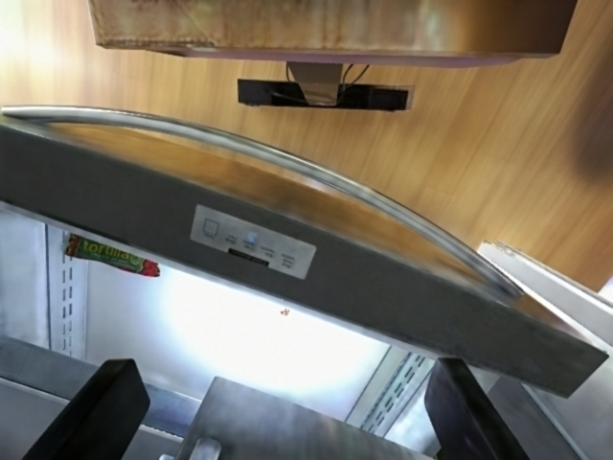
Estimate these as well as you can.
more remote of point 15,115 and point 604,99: point 604,99
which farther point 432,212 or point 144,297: point 432,212
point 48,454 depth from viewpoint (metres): 0.048
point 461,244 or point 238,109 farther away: point 238,109
